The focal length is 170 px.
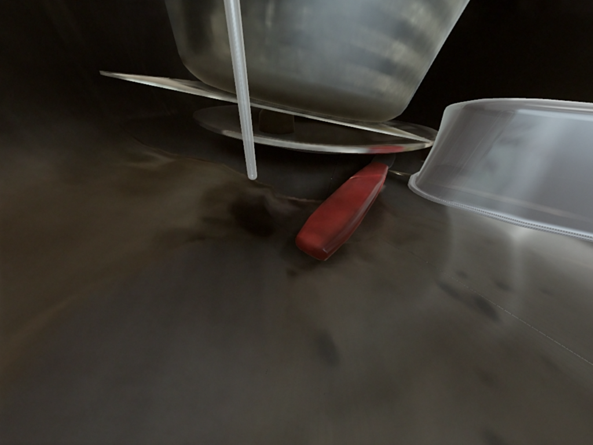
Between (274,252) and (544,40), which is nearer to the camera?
(274,252)

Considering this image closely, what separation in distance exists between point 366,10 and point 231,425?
156mm

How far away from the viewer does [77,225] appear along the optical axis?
6.3 centimetres

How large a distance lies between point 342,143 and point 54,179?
190 millimetres

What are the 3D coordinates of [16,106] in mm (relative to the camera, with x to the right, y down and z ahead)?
(-113, -46, 69)

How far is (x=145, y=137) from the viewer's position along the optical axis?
0.125 meters

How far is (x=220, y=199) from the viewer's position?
10.1cm

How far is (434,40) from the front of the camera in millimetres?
107

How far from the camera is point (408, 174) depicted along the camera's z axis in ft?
0.439

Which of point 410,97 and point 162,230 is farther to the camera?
point 410,97

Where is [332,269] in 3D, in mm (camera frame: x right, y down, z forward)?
(14, 19, 70)

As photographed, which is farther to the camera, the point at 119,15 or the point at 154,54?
the point at 154,54

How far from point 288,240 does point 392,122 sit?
0.816ft

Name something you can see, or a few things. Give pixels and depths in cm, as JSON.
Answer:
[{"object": "red-handled knife", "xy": [340, 214], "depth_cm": 7.6}, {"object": "plastic container", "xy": [535, 174], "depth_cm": 7.4}]

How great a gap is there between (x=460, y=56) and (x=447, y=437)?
30.6 cm

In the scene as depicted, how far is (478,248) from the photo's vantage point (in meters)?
0.084

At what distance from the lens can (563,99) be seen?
12.6 cm

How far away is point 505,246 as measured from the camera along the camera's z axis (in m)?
0.086
